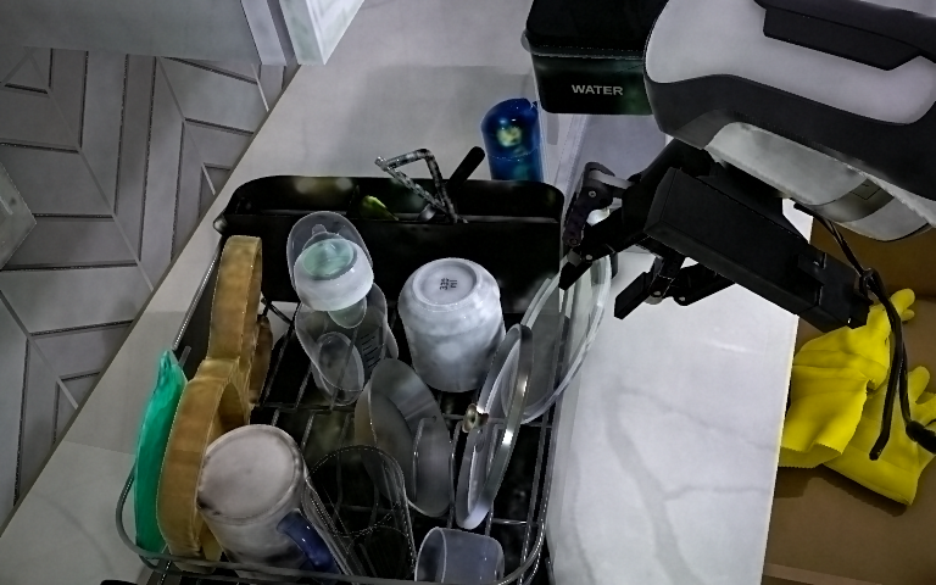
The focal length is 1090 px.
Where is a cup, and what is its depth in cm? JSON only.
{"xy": [463, 330], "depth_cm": 85.3}
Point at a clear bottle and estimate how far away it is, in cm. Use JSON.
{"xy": [349, 343], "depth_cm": 87.4}
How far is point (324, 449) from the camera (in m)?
0.95
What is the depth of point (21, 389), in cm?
95.7
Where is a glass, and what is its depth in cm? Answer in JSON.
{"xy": [357, 510], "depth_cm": 81.0}
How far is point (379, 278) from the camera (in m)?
0.97
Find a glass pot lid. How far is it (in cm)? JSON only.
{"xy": [492, 416], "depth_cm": 79.3}
